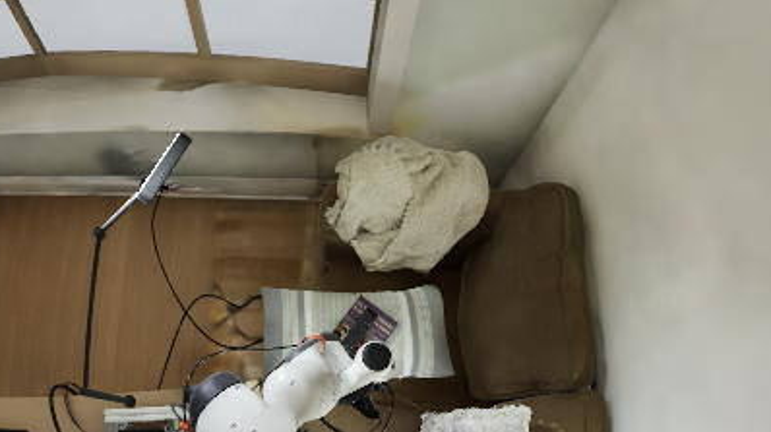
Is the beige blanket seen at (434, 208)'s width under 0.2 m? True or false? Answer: false
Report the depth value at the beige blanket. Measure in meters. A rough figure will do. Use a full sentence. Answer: The camera is separated from the beige blanket by 1.5 m.
